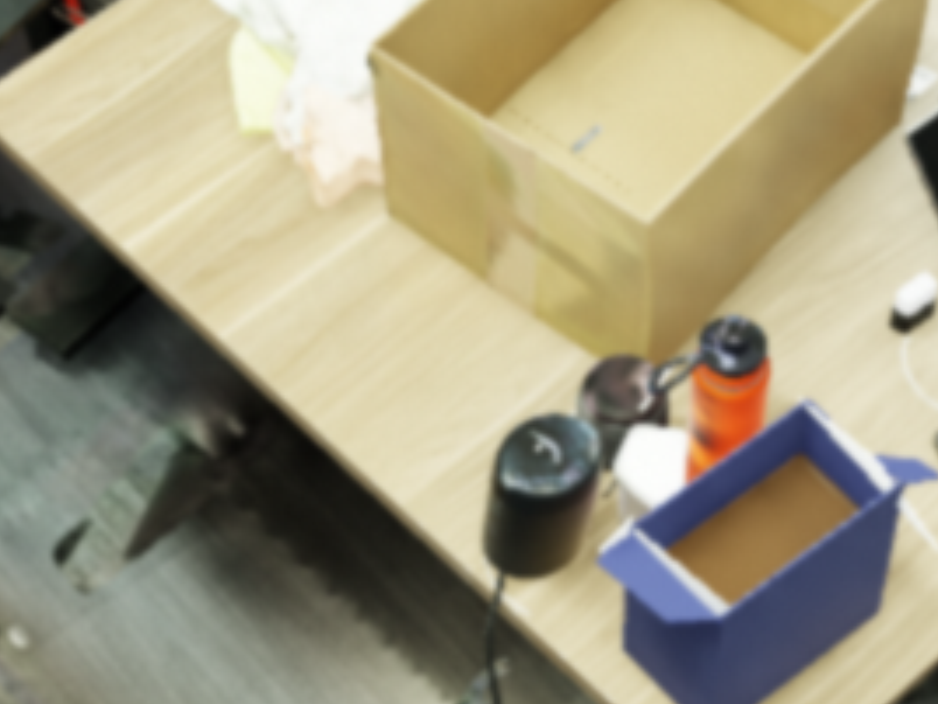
Q1. For a 0.73ft opening, is the black speaker @ [554, 460] narrow enough? Yes or no?
A1. Yes.

Q2. Can you tell how far the blue box @ [785, 576] is from the camera (feet)? Number only.
A2. 7

Q3. Please tell me the depth of the peach cloth @ [330, 166] as seen from the camera. I need it in feet. Number only.
A3. 9

